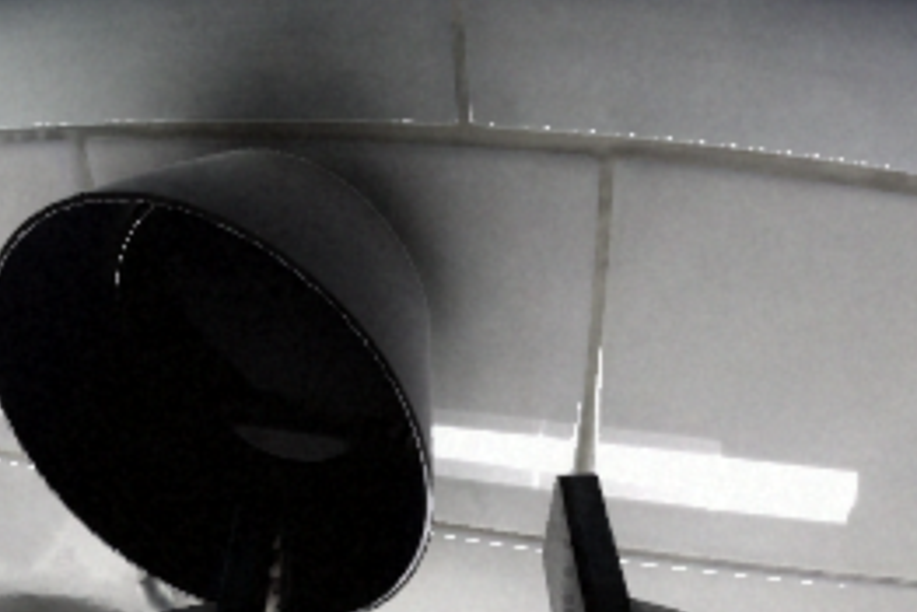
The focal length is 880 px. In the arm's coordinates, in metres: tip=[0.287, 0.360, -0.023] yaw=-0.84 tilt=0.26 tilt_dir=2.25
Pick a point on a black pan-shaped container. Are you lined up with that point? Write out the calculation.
Black pan-shaped container: pixel (162, 306)
Where the gripper would land: (425, 490)
Error right in the image: about -0.065 m
Error up in the image: about 0.006 m
Image right, in the arm's axes = (cos(yaw), sin(yaw)) = (cos(-0.84), sin(-0.84)) = (0.667, -0.745)
Image up, in the arm's axes = (-sin(yaw), cos(yaw)) = (0.745, 0.667)
Move = error right * image right + error up * image up = -0.065 * (0.667, -0.745) + 0.006 * (0.745, 0.667) = (-0.039, 0.052) m
Target = tip + move = (0.287, 0.360) + (-0.039, 0.052) = (0.248, 0.412) m
Distance to move = sqrt((-0.039)^2 + 0.052^2) = 0.065 m
Lined up (within 0.02 m)? 0.065 >= 0.02, so no
